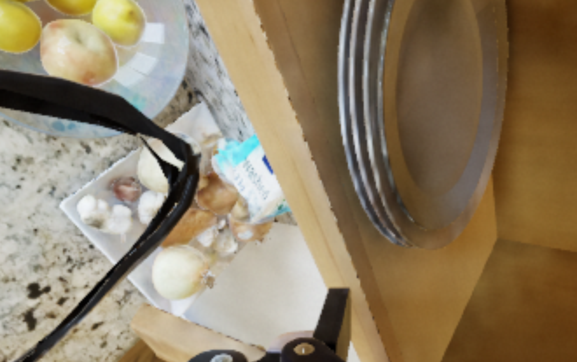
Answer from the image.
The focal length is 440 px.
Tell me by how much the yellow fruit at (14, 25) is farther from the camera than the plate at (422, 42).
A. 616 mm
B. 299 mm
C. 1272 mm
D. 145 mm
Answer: B
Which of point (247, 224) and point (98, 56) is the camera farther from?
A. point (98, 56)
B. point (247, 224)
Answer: B
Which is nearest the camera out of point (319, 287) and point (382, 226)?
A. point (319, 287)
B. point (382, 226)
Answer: B
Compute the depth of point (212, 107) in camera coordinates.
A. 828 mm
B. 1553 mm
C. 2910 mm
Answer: A
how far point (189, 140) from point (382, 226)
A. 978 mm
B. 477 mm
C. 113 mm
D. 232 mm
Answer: B
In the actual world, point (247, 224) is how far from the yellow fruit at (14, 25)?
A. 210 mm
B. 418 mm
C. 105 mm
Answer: B
